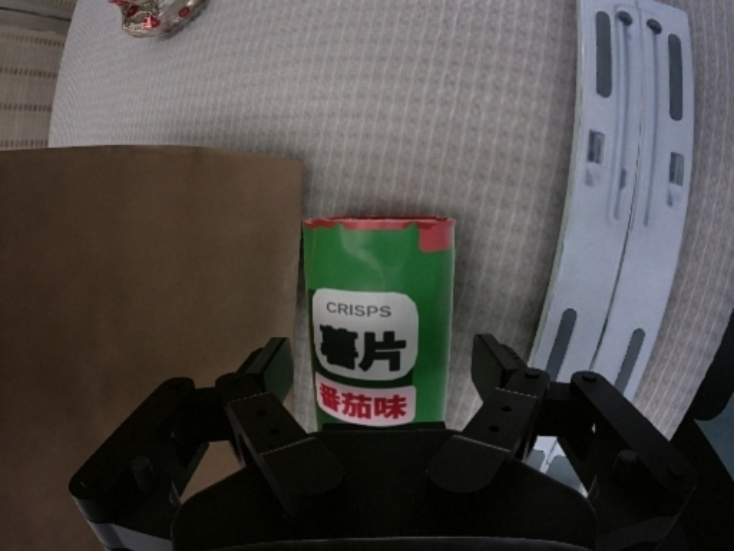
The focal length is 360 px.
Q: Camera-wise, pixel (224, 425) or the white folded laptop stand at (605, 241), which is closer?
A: pixel (224, 425)
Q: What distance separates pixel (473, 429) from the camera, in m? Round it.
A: approx. 0.07m
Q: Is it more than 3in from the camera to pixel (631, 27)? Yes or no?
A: yes
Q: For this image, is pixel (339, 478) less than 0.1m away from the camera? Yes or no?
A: yes
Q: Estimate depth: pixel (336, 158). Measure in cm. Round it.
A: approx. 19cm
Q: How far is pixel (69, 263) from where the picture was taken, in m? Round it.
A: approx. 0.08m
